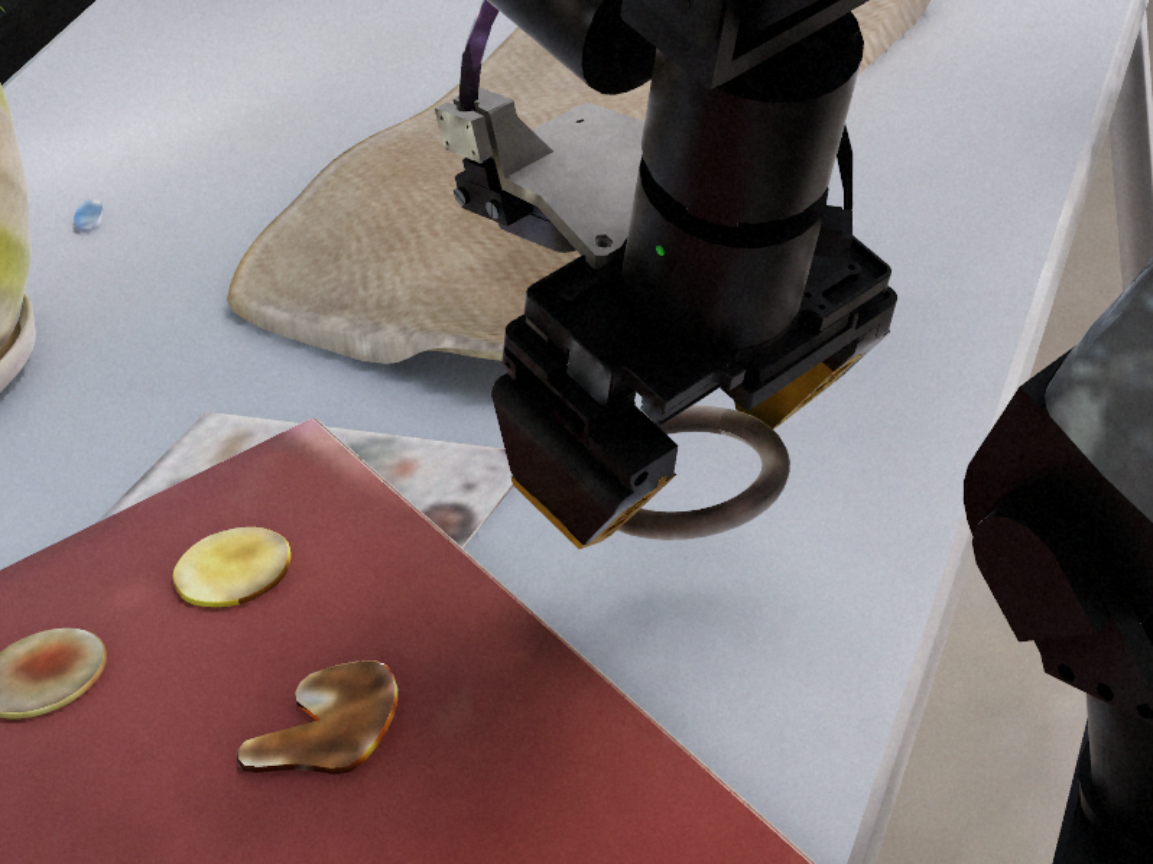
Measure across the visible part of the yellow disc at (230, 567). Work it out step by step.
True span ≈ 4.4 cm
Endpoints: (174, 586), (290, 548)
Apparent span = √((290 − 174)² + (586 − 548)²) = 122 px
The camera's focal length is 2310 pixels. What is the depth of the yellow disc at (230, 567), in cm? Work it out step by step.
Depth = focal length × true span / apparent span = 2310 × 4.4 / 122 = 83.3 cm
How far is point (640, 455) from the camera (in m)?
0.705
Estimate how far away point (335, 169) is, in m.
1.100
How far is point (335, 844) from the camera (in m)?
0.724
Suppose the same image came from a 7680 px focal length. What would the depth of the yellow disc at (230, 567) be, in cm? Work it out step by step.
Depth = focal length × true span / apparent span = 7680 × 4.4 / 122 = 277.0 cm
